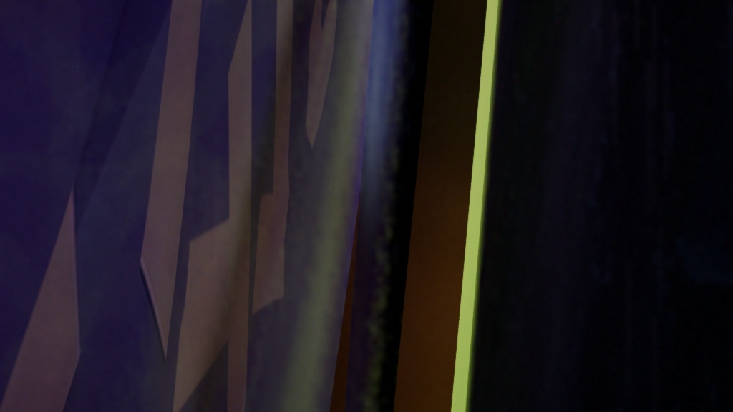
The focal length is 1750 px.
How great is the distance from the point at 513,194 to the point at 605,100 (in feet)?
1.980

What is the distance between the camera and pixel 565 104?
1230mm

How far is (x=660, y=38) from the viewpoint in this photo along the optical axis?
81.9 cm

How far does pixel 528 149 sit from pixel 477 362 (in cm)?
34.0

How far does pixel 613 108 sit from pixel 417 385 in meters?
1.157

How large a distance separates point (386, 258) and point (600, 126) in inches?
8.63

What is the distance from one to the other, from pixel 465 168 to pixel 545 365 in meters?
1.272

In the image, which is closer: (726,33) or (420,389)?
(726,33)

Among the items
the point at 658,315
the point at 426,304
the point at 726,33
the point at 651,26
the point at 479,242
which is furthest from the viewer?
the point at 426,304

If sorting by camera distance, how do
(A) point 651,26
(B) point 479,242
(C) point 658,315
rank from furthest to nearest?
(B) point 479,242, (A) point 651,26, (C) point 658,315

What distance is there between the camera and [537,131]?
4.701 feet

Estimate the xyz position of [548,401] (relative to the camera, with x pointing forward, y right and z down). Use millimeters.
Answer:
(1069, 111, 119)

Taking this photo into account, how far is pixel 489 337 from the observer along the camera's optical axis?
1.650 metres

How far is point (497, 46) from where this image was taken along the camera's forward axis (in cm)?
223.8

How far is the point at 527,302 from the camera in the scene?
4.293ft

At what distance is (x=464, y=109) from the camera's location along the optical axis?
97.26 inches

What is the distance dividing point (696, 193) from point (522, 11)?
1204 mm

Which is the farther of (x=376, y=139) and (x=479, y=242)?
(x=479, y=242)

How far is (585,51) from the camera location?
3.758 ft

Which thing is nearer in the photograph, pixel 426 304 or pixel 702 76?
pixel 702 76

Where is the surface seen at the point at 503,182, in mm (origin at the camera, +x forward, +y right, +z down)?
(1761, 138, -24)

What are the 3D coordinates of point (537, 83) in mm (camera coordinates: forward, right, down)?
(1512, 147, -106)

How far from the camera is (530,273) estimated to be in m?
1.313
